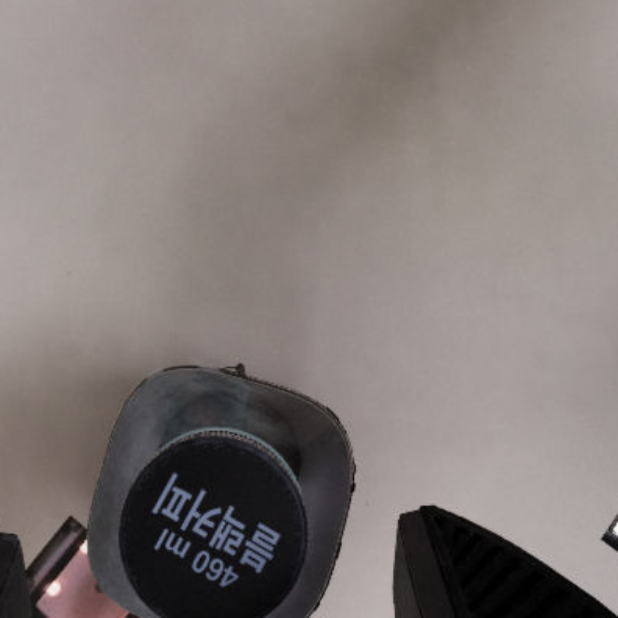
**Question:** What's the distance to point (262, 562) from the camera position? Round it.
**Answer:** Approximately 6 inches

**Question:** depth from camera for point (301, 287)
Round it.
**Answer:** Approximately 12 inches

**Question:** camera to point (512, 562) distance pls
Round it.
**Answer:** Approximately 5 inches

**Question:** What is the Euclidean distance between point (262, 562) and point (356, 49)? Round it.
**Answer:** Approximately 10 inches

